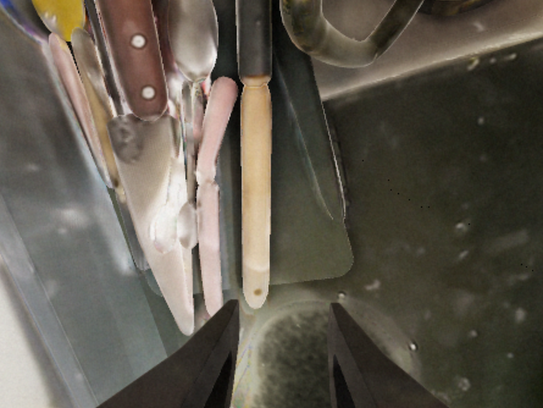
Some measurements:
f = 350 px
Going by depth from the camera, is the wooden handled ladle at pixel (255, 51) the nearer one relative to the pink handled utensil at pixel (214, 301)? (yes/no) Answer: Yes.
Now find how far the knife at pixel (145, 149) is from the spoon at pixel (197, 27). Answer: Roughly 81 mm.
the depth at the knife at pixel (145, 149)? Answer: Roughly 223 mm.
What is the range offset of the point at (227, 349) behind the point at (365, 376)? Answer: Roughly 26 mm.
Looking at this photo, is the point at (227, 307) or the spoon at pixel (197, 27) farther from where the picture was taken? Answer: The spoon at pixel (197, 27).
